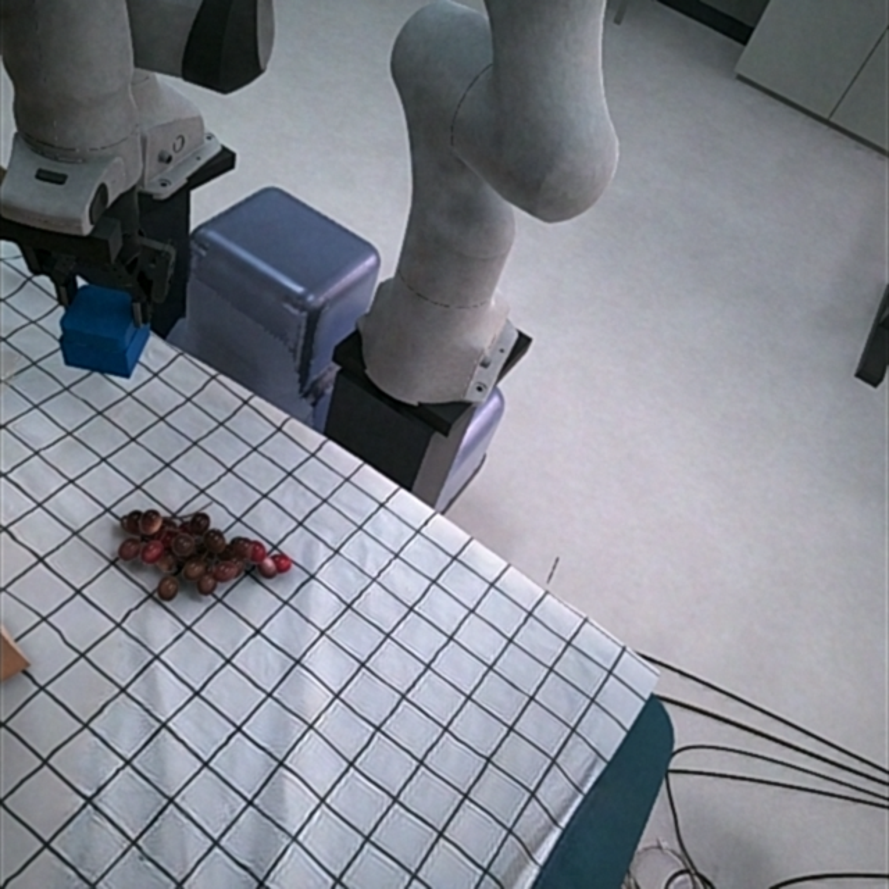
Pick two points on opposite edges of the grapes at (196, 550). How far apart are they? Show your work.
Physical size ≈ 12.7 cm
Opposite edges: (119, 559), (262, 543)
Apparent size = √((262 - 119)² + (559 - 543)²) = 144 px
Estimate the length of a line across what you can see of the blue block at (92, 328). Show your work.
Physical size ≈ 8.8 cm
Opposite edges: (59, 321), (148, 340)
Apparent size = √((148 - 59)² + (340 - 321)²) = 91 px
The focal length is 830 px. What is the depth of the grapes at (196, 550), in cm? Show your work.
Distance from the camera = focal length · physical size / apparent size = 830 · 12.7 / 144 = 73.2 cm
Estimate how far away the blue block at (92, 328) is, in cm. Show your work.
Distance from the camera = focal length · physical size / apparent size = 830 · 8.8 / 91 = 80.3 cm
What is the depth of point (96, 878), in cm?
60.8
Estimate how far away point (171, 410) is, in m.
0.89
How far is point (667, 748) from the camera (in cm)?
79.3
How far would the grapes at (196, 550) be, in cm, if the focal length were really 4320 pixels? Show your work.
Distance from the camera = focal length · physical size / apparent size = 4320 · 12.7 / 144 = 381.0 cm
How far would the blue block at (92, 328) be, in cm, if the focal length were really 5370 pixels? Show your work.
Distance from the camera = focal length · physical size / apparent size = 5370 · 8.8 / 91 = 519.3 cm
